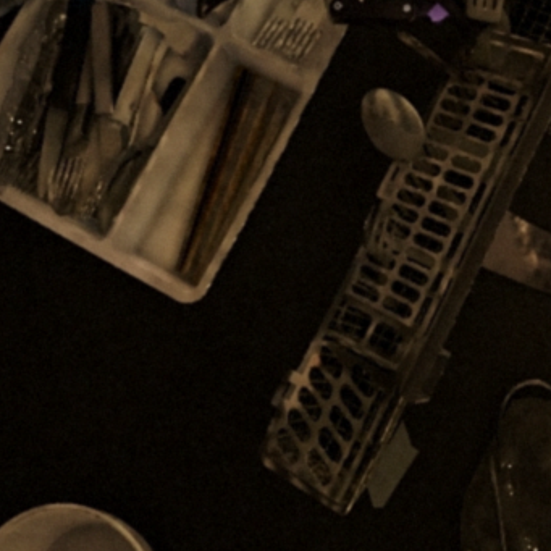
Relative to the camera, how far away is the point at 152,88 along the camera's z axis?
2.547 feet

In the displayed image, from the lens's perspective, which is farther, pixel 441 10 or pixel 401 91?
pixel 401 91

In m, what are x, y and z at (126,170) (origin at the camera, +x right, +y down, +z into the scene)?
(-0.134, -0.095, 0.757)

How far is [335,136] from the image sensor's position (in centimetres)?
74.5

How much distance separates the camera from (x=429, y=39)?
0.734m

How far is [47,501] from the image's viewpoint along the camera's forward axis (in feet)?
2.542

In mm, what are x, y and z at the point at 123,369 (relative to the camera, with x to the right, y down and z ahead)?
(-135, 82, 770)

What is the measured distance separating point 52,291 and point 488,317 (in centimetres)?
39.6

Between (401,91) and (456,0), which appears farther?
(401,91)

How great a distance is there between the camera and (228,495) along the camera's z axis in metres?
0.740

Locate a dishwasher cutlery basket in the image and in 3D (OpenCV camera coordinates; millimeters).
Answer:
[530,62], at (195, -162, 612)

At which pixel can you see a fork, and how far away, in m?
(492,15), 0.508 m

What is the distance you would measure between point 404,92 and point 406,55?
35 mm

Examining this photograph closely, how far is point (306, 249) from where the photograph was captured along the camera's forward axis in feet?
2.437

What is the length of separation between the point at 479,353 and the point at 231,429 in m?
0.223

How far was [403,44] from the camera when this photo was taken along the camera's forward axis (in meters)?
0.739

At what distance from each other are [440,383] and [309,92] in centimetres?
27.1

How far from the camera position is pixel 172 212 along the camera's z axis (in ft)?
2.524
